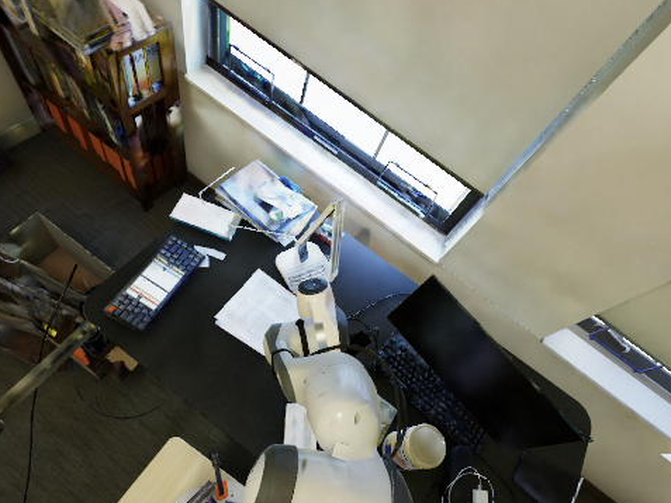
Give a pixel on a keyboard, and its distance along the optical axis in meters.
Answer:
(170, 247), 1.340 meters

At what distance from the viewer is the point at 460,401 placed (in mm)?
1267

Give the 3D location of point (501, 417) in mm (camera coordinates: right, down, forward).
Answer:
(473, 475, 1164)

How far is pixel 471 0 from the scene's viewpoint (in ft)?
3.227

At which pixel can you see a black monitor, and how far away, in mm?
(455, 363), 1198 mm

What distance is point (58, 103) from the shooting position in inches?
77.02

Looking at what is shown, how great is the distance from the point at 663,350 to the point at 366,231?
42.97 inches

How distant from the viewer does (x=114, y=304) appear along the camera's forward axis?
1207mm

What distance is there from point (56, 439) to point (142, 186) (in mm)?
1151

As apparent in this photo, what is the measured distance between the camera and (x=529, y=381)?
1019 mm

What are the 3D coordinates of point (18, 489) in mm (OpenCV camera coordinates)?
(-1178, 889, 1557)

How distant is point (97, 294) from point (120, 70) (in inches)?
32.48

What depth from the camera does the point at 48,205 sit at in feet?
6.922

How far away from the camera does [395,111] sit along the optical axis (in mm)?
1318

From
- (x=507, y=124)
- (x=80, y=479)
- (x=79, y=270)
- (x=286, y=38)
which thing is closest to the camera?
(x=507, y=124)

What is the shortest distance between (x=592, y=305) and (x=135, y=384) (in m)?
1.813

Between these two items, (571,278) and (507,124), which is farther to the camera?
(571,278)

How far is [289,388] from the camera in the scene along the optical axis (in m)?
0.682

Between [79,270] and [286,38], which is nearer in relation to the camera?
[286,38]
